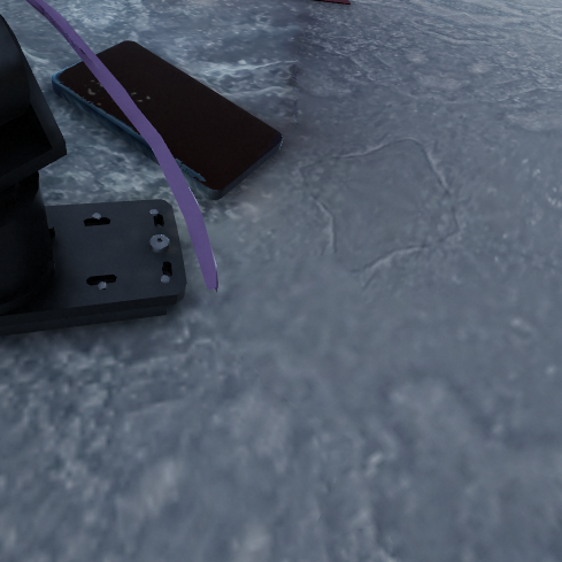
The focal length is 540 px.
farthest of point (x=140, y=130) and point (x=97, y=284) = point (x=97, y=284)
distant one of point (x=145, y=129), point (x=123, y=207) = point (x=123, y=207)
farther item, point (x=143, y=216) vs point (x=10, y=164) = point (x=143, y=216)
